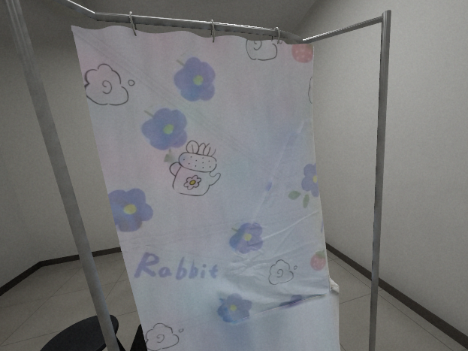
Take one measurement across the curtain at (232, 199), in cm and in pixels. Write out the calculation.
Physical size ≈ 62.9 cm
Endpoints: (115, 225), (317, 181)
Size in the image = √((317 − 115)² + (225 − 181)²) = 207 px
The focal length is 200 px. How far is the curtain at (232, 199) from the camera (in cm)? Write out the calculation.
Depth = focal length × physical size ÷ size in the image = 200 × 62.9 ÷ 207 = 60.8 cm
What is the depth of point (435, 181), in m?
1.302
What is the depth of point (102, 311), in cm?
47.9
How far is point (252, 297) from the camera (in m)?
0.702
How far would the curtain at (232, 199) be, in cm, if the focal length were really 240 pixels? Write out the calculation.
Depth = focal length × physical size ÷ size in the image = 240 × 62.9 ÷ 207 = 72.9 cm
